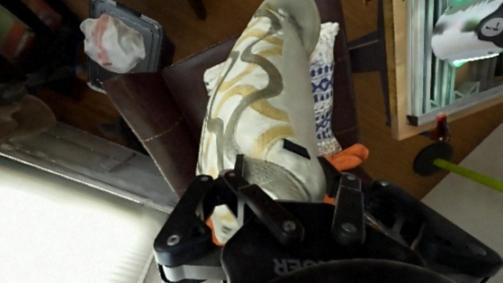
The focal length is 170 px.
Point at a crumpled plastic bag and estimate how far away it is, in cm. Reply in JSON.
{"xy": [106, 33], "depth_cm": 76.1}
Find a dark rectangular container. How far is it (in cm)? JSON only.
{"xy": [166, 59], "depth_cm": 102.3}
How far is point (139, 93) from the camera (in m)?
0.605
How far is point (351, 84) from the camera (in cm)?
62.2
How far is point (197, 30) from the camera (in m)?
1.087
